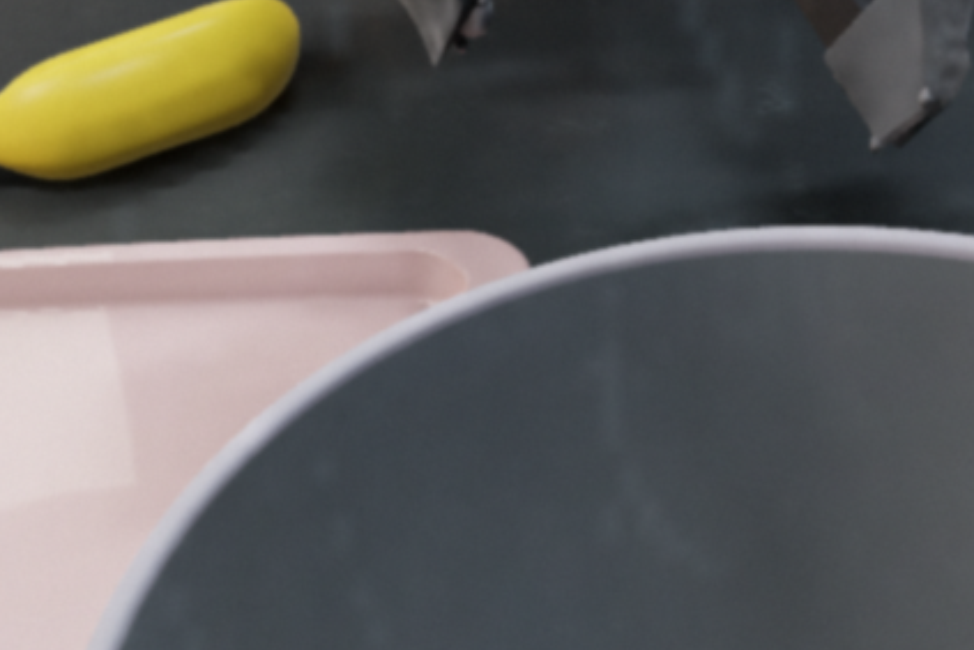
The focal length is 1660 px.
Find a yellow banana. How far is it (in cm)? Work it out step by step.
Pixel: (201, 97)
Endpoints: (104, 39), (144, 156)
Span in the image = √((144 − 104)² + (156 − 39)²) = 124 px
Actual span ≈ 3.0 cm
Depth = focal length × actual span / span in the image = 1660 × 3.0 / 124 = 40.2 cm
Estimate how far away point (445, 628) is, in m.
0.192
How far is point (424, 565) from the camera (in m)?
0.186
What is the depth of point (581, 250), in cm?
35.4
